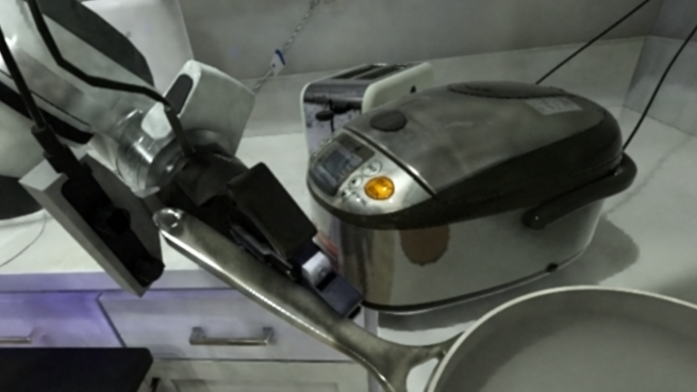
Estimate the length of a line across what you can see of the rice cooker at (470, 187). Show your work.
Physical span ≈ 22.6 cm
Endpoints: (441, 86), (500, 291)
Apparent span = sqrt((500 - 441)^2 + (291 - 86)^2) = 213 px
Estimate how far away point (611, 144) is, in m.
0.345
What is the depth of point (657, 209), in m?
0.542
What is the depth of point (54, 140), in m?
0.205
